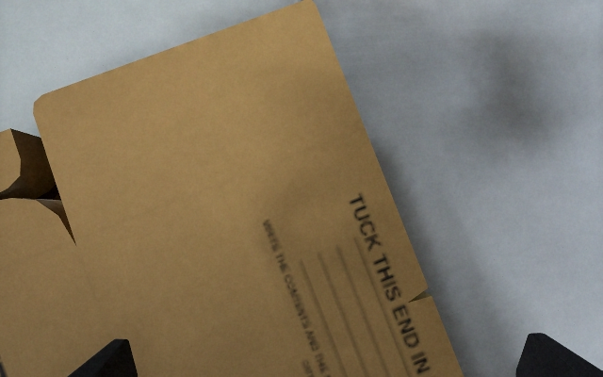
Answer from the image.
depth of the surface at 594,68
Report lengths in millimetres. Write numbers in words. two hundred fifty-two millimetres
Checking: how far is the surface at 448,59 from the surface at 10,223? Report lengths in millimetres. Write numbers in words. two hundred twenty-two millimetres
Of the surface at 448,59 and the surface at 381,304, which lies nearer to the camera? the surface at 381,304
How far into the scene is the surface at 236,172, counting from the camera? Report lengths in millimetres. Write numbers in words. one hundred fifty-one millimetres
